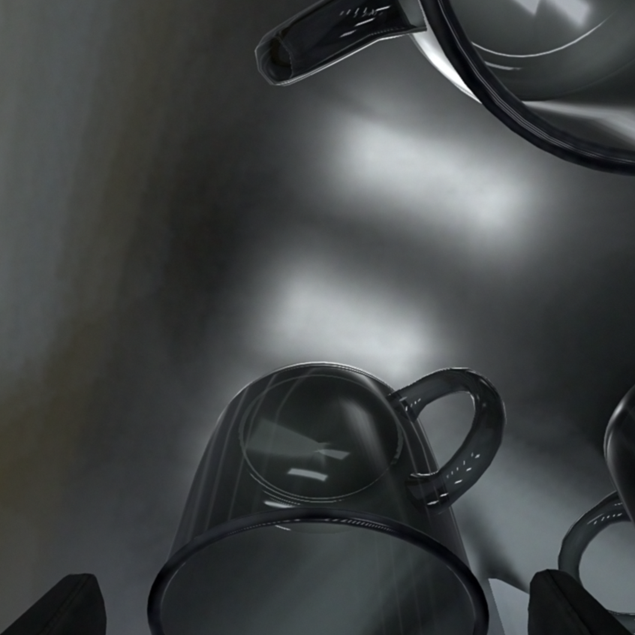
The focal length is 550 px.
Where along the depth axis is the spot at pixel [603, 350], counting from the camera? around 118 millimeters
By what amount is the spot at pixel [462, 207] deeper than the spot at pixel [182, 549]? around 27 millimeters
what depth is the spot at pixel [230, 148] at around 100 millimeters
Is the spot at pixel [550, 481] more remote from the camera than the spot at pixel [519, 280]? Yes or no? yes
